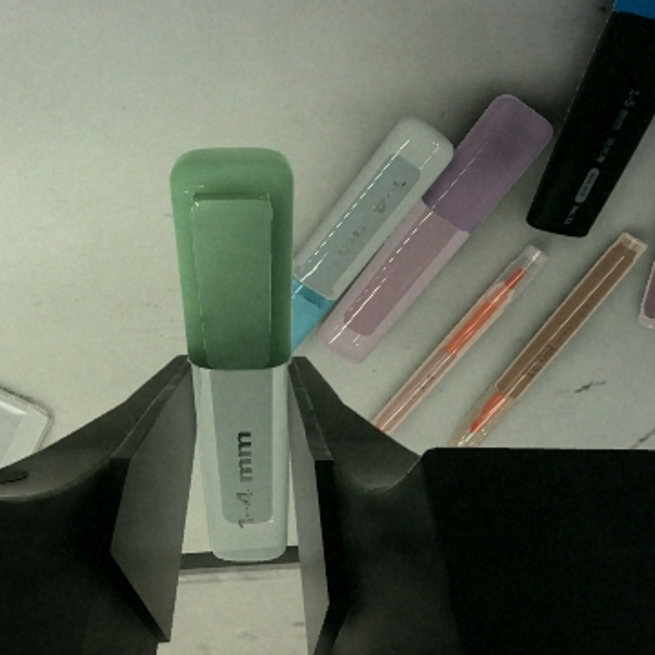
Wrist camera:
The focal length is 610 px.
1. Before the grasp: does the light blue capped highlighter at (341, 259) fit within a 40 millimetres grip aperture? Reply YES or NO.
YES
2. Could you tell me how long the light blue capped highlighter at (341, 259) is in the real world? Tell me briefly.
My estimate is 73 millimetres.
